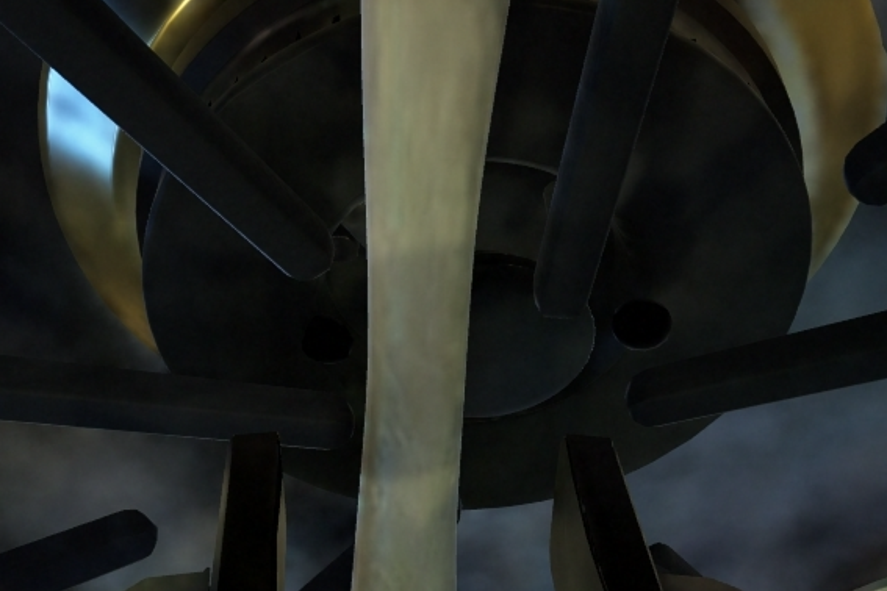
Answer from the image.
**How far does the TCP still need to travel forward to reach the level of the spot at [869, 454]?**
109 millimetres

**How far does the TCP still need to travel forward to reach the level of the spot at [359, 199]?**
49 millimetres

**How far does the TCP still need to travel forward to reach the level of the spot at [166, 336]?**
55 millimetres

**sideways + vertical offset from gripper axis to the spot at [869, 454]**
right 114 millimetres, down 69 millimetres

